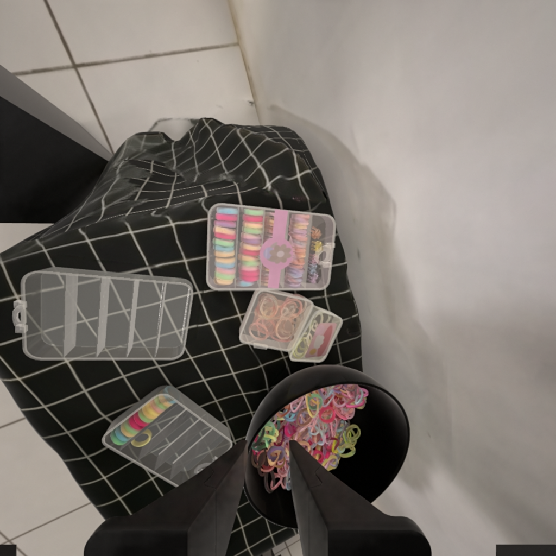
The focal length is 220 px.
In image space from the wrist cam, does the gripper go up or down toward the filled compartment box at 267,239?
Up

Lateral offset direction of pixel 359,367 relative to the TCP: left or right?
Right

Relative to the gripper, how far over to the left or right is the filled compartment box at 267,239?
0.4 centimetres to the left

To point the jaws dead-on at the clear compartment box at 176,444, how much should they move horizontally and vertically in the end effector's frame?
11.1 centimetres to the left, 9.2 centimetres down

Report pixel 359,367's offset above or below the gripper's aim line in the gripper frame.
2.3 centimetres down

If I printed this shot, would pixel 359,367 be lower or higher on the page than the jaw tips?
Higher

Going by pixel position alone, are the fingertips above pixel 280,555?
Yes

